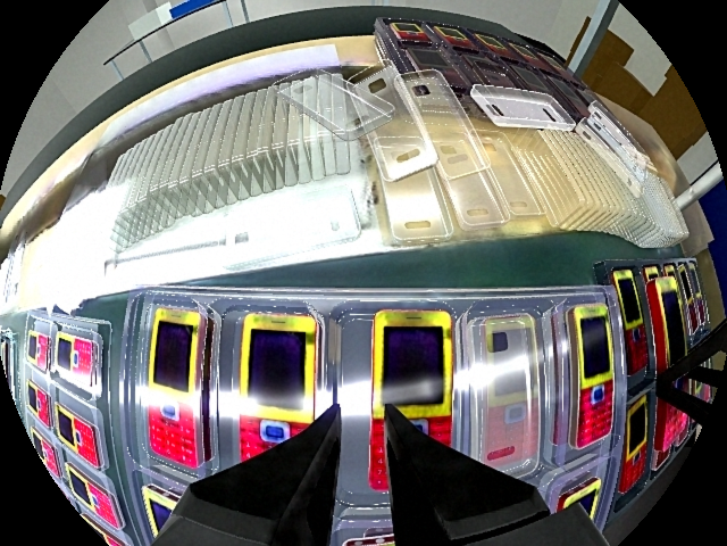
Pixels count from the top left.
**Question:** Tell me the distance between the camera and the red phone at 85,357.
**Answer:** 153 millimeters

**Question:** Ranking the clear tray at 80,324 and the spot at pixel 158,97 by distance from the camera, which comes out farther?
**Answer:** the spot at pixel 158,97

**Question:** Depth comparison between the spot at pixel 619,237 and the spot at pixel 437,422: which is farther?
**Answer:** the spot at pixel 619,237

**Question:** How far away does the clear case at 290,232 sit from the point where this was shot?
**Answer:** 215 millimeters

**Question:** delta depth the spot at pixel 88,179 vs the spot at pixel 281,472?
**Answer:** 221 millimeters

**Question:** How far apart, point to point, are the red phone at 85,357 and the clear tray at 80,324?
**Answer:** 40 millimeters

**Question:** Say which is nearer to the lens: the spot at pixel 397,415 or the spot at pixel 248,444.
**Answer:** the spot at pixel 397,415

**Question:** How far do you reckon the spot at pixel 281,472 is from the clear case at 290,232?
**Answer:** 197 millimeters

